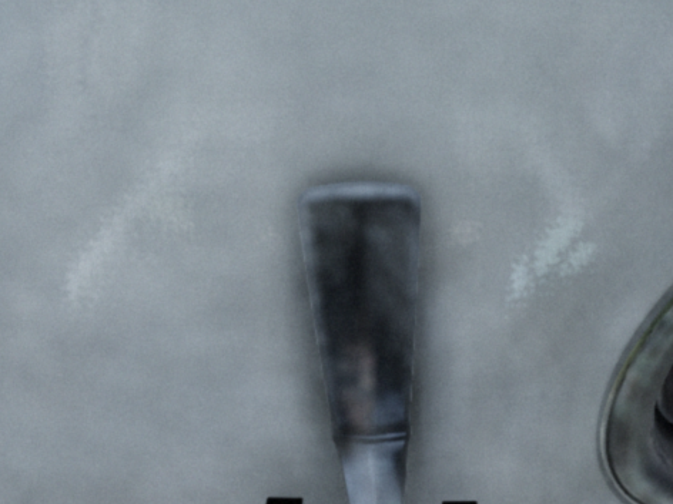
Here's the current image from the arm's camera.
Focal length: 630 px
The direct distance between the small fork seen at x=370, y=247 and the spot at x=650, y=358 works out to 7.1 centimetres.
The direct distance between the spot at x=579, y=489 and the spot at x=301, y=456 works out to 7.0 centimetres.
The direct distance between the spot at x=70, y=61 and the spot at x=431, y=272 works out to 7.2 centimetres.
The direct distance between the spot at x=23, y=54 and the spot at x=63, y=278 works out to 4.4 centimetres.
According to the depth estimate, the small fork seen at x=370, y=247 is 10.4 centimetres from the camera.
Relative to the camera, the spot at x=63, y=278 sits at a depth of 11.7 centimetres.
